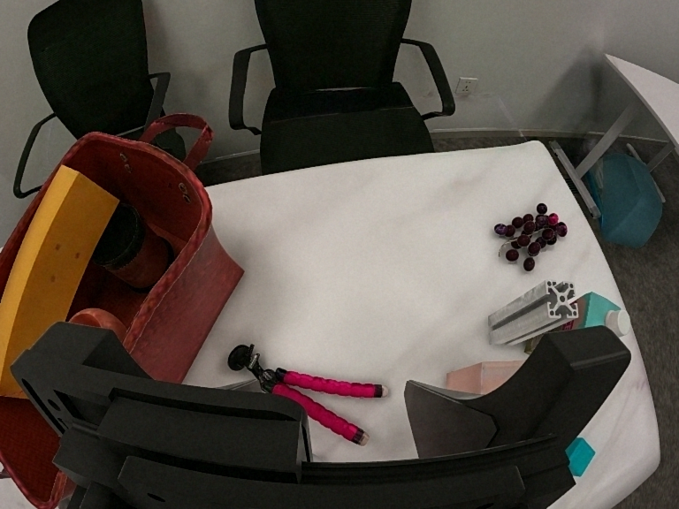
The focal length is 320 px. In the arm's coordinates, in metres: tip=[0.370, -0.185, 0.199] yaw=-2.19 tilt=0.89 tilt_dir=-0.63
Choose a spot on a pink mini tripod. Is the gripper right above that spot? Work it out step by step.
Pink mini tripod: at (365, 390)
Going straight down, the gripper lands at: (333, 390)
Error right in the image ≈ 0.035 m
Error up in the image ≈ -0.001 m
Image right, in the arm's axes = (cos(yaw), sin(yaw)) = (cos(-2.19), sin(-2.19)) = (-0.580, -0.814)
Image up, in the arm's axes = (-sin(yaw), cos(yaw)) = (0.814, -0.580)
Move = error right × image right + error up × image up = 0.035 × (-0.580, -0.814) + (-0.001) × (0.814, -0.580) = (-0.021, -0.028) m
New position = tip + move = (0.370, -0.185) + (-0.021, -0.028) = (0.349, -0.213) m
Length of the move = √((-0.021)² + (-0.028)²) = 0.035 m
Lined up (within 0.02 m)? 0.035 ≥ 0.02, so no
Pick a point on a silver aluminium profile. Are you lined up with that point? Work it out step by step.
Silver aluminium profile: at (541, 310)
Going straight down, the gripper lands at: (333, 390)
Error right in the image ≈ 0.197 m
Error up in the image ≈ 0.057 m
Image right, in the arm's axes = (cos(yaw), sin(yaw)) = (cos(-2.19), sin(-2.19)) = (-0.580, -0.814)
Image up, in the arm's axes = (-sin(yaw), cos(yaw)) = (0.814, -0.580)
Move = error right × image right + error up × image up = 0.197 × (-0.580, -0.814) + 0.057 × (0.814, -0.580) = (-0.068, -0.193) m
New position = tip + move = (0.370, -0.185) + (-0.068, -0.193) = (0.302, -0.378) m
Length of the move = √((-0.068)² + (-0.193)²) = 0.205 m
Lined up (within 0.02 m)? 0.205 ≥ 0.02, so no
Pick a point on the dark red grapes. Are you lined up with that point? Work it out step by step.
Dark red grapes: at (551, 240)
Going straight down, the gripper lands at: (333, 390)
Error right in the image ≈ 0.324 m
Error up in the image ≈ 0.185 m
Image right, in the arm's axes = (cos(yaw), sin(yaw)) = (cos(-2.19), sin(-2.19)) = (-0.580, -0.814)
Image up, in the arm's axes = (-sin(yaw), cos(yaw)) = (0.814, -0.580)
Move = error right × image right + error up × image up = 0.324 × (-0.580, -0.814) + 0.185 × (0.814, -0.580) = (-0.037, -0.371) m
New position = tip + move = (0.370, -0.185) + (-0.037, -0.371) = (0.333, -0.556) m
Length of the move = √((-0.037)² + (-0.371)²) = 0.373 m
Lined up (within 0.02 m)? 0.373 ≥ 0.02, so no
